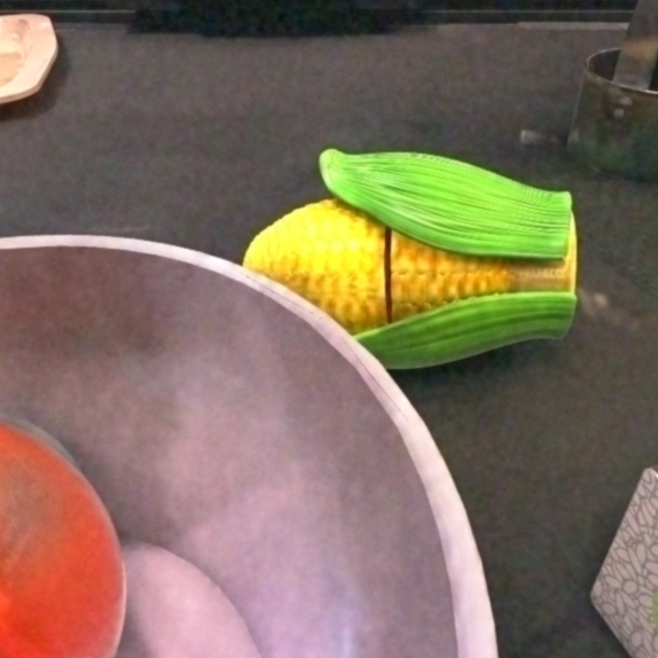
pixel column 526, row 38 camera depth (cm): 37
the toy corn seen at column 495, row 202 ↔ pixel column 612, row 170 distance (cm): 12
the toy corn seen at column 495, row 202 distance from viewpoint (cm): 14
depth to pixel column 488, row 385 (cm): 15
